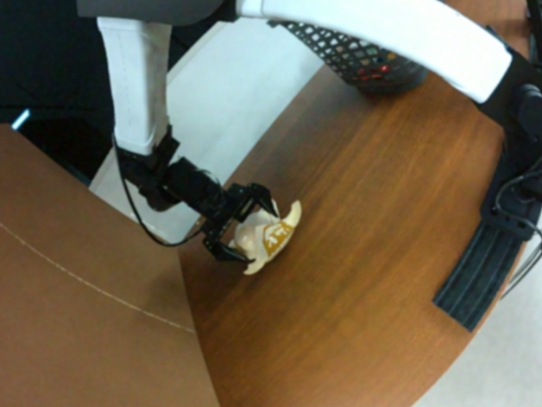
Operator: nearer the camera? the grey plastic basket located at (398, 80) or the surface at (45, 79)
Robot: the grey plastic basket located at (398, 80)
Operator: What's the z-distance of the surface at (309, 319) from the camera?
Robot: 33.3 cm
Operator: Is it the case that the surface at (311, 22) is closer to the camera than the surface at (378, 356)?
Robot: yes
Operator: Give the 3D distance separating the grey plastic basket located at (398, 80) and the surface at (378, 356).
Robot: 47.8 cm
